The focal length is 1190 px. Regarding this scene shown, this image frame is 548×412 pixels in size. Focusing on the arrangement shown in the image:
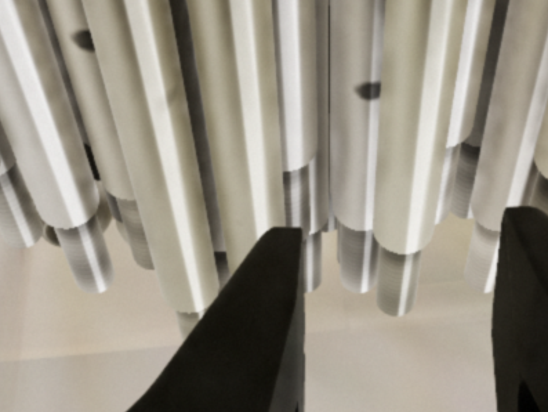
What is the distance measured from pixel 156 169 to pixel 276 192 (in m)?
0.02

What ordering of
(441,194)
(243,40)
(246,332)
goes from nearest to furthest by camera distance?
(246,332), (243,40), (441,194)

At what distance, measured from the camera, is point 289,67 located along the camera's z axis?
12.7 centimetres

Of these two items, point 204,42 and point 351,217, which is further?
point 351,217

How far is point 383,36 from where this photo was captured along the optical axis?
12.4 centimetres

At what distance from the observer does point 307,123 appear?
0.14 m

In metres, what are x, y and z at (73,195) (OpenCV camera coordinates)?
(-0.025, -0.001, 0.148)

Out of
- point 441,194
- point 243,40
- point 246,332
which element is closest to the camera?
point 246,332

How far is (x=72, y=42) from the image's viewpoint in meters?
0.12

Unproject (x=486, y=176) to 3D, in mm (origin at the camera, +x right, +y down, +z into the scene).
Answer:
(27, -4, 152)

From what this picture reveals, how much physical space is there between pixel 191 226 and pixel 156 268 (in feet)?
0.04

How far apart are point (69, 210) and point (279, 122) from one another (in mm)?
31

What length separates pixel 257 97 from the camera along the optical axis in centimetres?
12.2

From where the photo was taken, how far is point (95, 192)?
15.4 centimetres

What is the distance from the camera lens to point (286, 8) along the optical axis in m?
0.12

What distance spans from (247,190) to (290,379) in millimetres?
55

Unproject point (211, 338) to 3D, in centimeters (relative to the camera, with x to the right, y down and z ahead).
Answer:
(-0.4, 0.8, 7.8)

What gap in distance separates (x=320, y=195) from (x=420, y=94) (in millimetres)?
46

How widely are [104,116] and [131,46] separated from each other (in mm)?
22

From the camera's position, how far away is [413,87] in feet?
0.40

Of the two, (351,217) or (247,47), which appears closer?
(247,47)

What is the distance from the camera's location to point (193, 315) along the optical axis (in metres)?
0.17
